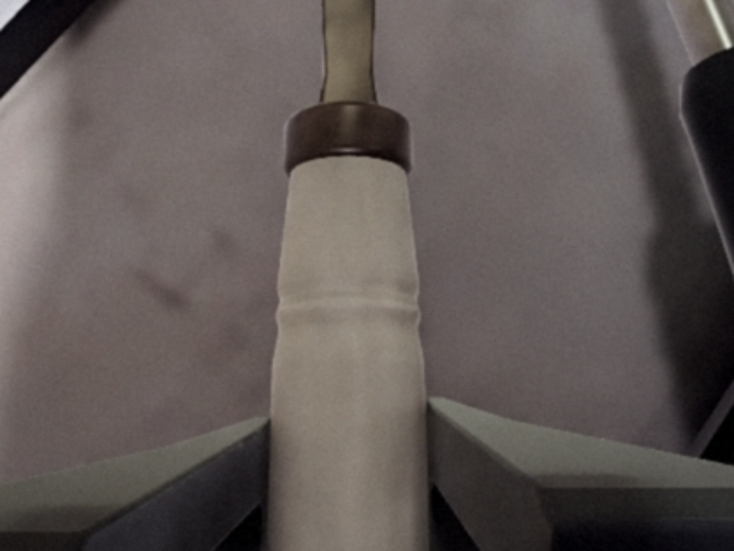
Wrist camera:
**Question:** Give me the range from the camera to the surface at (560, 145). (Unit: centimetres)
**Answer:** 20.0

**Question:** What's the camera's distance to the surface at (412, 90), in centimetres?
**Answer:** 20.3

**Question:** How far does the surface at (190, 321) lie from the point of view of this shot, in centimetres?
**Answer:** 19.2

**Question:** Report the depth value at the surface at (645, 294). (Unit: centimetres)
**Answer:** 19.3

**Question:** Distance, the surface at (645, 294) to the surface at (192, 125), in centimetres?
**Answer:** 10.8

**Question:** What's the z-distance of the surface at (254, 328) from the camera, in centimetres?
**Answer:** 19.2

